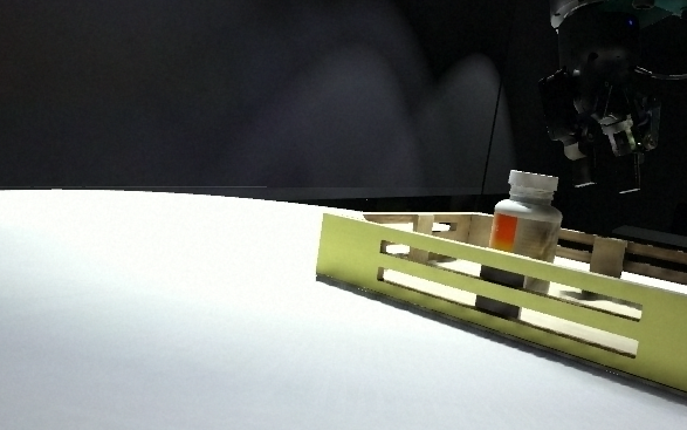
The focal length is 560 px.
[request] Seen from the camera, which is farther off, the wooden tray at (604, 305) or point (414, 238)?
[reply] the wooden tray at (604, 305)
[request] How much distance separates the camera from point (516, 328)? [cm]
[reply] about 34.8 cm
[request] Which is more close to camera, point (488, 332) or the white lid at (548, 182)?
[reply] point (488, 332)
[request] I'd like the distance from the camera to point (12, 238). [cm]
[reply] about 43.9 cm
